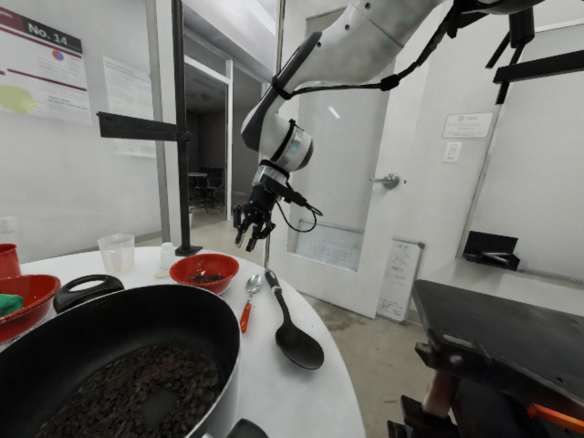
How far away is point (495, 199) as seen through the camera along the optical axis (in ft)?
4.337

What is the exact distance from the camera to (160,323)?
12.88 inches

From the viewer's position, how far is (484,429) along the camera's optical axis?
162mm

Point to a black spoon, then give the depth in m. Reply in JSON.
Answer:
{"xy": [289, 347], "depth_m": 0.364}

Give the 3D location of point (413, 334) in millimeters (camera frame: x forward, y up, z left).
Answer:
(1503, -773, -769)

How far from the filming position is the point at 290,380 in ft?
1.017

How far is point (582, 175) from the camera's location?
1183mm

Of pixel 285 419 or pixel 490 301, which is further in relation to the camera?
pixel 490 301

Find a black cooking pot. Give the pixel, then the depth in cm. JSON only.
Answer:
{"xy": [60, 362], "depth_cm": 23.2}

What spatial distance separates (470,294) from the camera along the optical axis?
0.347 m

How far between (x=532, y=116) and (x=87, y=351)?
6.157ft

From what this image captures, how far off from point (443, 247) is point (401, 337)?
637 mm

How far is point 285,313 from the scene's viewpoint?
40.8cm

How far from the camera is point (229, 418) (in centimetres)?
20.3

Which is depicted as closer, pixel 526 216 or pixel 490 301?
pixel 490 301

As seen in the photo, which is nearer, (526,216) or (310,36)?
(310,36)

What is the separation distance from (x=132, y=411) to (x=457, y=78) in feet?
5.996

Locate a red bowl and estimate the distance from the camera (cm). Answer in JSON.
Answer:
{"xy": [223, 263], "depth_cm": 55.4}

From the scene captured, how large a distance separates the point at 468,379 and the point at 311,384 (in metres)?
0.209

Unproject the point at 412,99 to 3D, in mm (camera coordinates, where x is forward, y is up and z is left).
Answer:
(1276, 668, -646)
